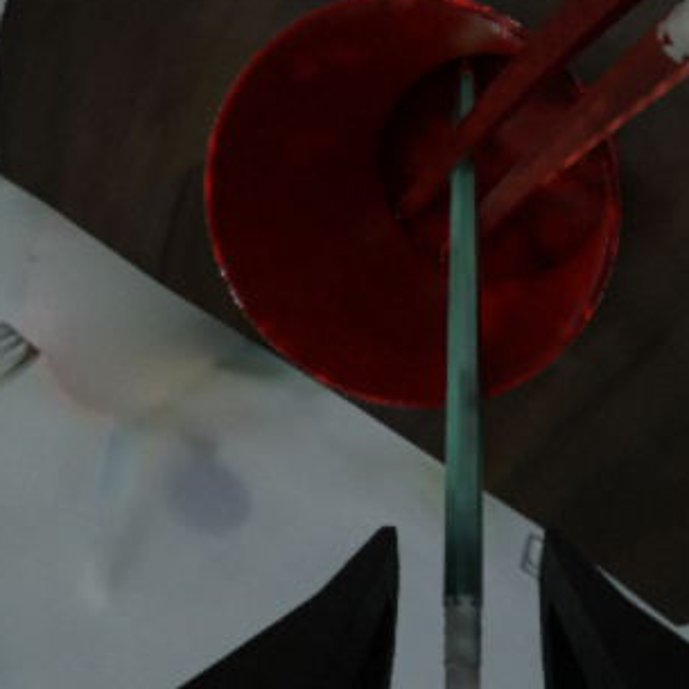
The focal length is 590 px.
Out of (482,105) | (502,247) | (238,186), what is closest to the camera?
(482,105)

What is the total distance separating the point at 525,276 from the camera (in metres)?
0.23

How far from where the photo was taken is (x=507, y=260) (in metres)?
0.23

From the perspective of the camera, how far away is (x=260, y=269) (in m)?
0.16

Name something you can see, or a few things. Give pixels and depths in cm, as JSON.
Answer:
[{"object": "teal green pencil", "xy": [466, 276], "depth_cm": 14.4}]

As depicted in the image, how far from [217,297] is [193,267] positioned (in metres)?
0.02

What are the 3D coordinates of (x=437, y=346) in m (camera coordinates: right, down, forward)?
(0.028, 0.001, 0.174)

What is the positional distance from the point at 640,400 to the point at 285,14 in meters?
0.23

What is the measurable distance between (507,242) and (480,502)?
0.14 meters

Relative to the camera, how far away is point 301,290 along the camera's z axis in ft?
0.57

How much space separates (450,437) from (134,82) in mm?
261

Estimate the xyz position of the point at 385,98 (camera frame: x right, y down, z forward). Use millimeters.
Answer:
(12, -94, 212)

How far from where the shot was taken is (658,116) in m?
0.19

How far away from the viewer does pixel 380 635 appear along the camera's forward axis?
0.10 metres

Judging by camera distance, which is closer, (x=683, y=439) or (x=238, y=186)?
(x=238, y=186)

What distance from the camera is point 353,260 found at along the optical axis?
204 millimetres

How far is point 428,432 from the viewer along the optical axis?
29.3 cm

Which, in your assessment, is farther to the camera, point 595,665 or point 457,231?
point 457,231
